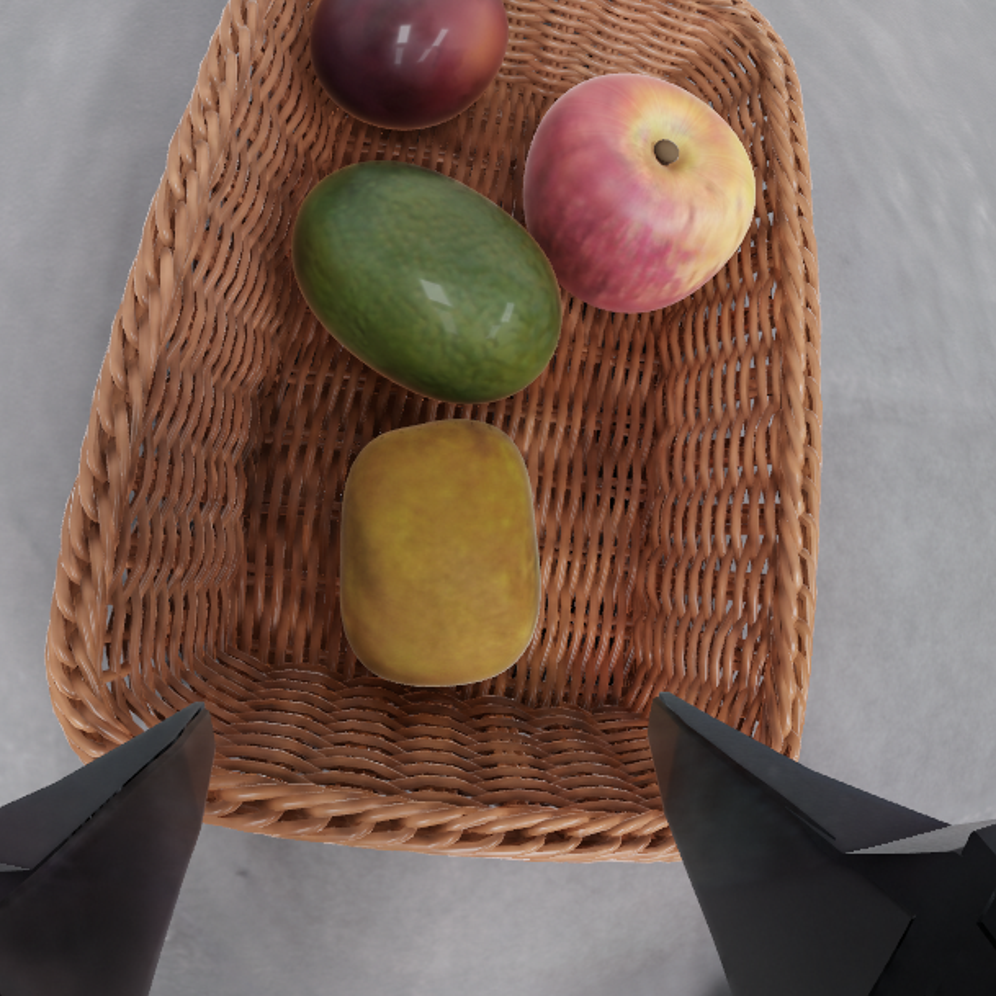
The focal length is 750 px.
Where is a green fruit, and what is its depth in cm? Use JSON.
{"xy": [401, 264], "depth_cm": 18.7}
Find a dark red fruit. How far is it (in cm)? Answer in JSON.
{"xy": [381, 36], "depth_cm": 20.1}
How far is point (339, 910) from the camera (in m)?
0.211
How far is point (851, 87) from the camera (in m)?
0.322
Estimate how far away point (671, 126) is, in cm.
19.7
